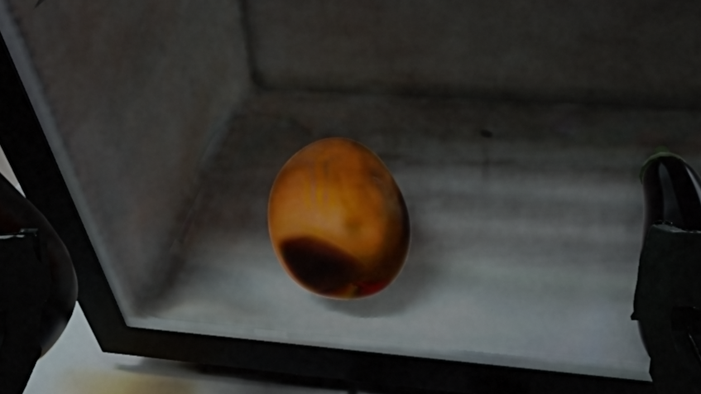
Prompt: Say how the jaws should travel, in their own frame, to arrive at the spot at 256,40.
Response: left by 60 mm, then down by 21 mm, then forward by 383 mm

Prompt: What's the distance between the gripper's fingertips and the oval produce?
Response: roughly 203 mm

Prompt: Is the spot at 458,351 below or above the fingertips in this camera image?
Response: below

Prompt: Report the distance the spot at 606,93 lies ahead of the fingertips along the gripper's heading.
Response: roughly 354 mm

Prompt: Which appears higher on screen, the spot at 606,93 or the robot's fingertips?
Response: the spot at 606,93

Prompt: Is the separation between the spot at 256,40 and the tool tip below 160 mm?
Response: no

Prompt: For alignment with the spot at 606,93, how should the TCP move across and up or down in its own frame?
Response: right by 189 mm, then down by 54 mm

